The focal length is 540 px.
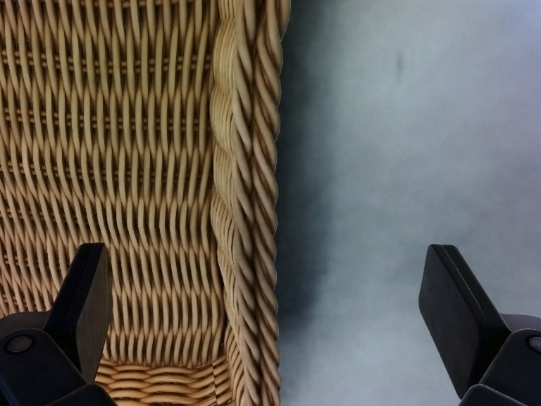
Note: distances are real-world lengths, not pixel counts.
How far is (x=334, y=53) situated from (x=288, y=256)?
0.331 ft

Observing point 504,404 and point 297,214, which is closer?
point 504,404

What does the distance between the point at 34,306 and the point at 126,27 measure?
15.9 centimetres

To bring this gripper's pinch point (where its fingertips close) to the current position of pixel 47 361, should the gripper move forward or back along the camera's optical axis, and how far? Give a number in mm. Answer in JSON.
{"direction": "back", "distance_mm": 64}

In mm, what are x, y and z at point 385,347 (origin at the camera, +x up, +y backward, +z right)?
(-77, -292, 61)

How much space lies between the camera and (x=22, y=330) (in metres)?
0.105

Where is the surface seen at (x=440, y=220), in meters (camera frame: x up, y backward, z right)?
(-0.008, -0.256, 0.079)

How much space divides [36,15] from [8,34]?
1.6cm

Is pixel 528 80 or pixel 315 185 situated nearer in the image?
pixel 528 80

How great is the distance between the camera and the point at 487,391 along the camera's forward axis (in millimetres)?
90

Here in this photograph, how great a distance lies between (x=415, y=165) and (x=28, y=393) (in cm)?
19.3

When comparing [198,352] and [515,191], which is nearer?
[515,191]

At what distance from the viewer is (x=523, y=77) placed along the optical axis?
22.4 cm

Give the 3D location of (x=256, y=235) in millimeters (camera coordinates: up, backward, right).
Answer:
(-12, -197, -5)

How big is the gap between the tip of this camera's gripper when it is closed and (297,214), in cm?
10.0

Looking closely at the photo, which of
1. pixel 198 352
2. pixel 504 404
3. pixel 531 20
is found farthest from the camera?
pixel 198 352

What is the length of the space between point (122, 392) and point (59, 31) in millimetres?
183

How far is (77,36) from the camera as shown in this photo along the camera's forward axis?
212 millimetres

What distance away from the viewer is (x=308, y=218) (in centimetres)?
26.0

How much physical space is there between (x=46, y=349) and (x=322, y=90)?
0.541 ft

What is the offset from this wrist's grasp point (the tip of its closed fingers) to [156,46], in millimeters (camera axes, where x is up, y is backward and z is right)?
(76, -54, -45)

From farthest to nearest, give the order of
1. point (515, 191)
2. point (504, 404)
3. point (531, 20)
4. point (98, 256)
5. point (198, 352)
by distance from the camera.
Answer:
point (198, 352)
point (515, 191)
point (531, 20)
point (98, 256)
point (504, 404)

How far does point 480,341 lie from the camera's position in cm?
11.5

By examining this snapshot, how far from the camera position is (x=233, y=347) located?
0.885 feet

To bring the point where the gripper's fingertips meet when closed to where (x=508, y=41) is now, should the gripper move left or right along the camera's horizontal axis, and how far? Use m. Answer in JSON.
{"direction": "right", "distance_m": 0.095}

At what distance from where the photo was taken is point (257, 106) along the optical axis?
0.176 m

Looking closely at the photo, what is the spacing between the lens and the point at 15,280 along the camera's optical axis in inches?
10.89
